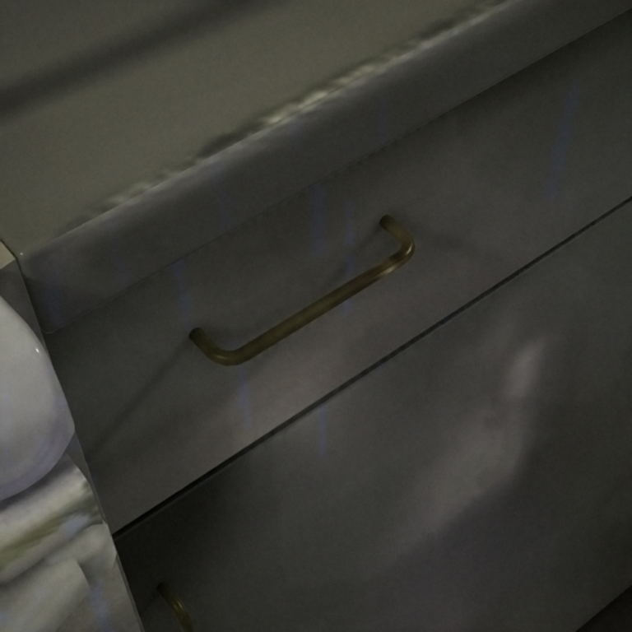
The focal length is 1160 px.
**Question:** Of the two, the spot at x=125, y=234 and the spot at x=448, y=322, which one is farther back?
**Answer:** the spot at x=448, y=322

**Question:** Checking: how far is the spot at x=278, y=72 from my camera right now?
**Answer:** ~41.2 centimetres

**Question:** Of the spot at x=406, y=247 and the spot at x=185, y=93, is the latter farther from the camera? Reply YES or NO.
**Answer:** NO

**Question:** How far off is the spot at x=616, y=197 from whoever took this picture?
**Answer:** ~65.0 centimetres

